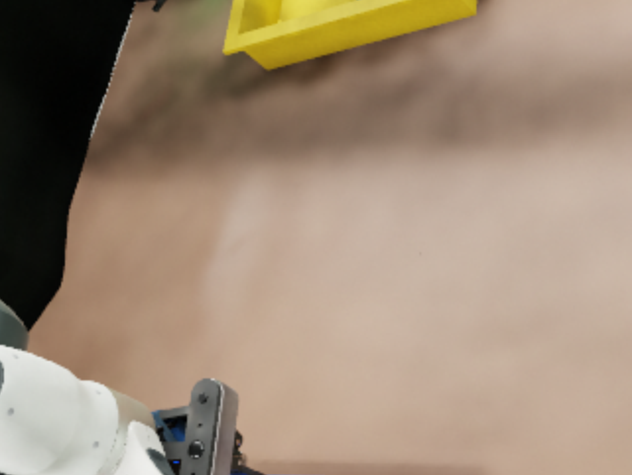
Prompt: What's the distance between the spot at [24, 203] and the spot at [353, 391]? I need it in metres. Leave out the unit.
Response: 0.63

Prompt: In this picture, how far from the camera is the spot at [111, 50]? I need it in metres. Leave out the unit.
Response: 1.92

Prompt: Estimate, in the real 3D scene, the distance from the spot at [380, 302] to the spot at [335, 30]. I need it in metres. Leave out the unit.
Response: 0.39

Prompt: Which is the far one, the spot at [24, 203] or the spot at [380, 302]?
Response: spot at [24, 203]

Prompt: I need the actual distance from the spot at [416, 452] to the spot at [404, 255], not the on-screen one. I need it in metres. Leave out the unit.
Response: 0.24

